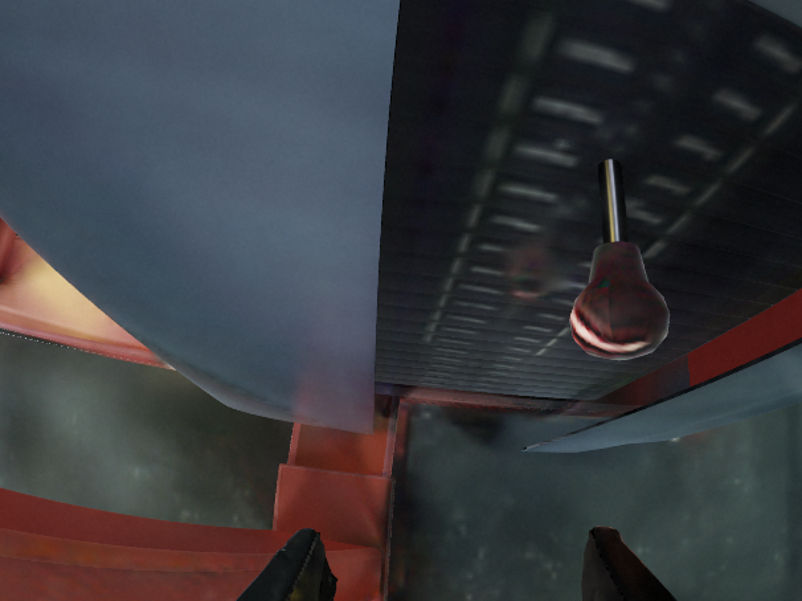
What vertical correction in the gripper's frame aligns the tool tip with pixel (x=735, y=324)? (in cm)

down: 5.2 centimeters

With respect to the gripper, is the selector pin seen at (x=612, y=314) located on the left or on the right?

right

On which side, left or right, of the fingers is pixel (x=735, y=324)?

right

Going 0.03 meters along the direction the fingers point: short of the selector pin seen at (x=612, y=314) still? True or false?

true

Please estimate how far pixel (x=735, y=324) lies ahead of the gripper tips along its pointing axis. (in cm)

around 18.0 centimeters

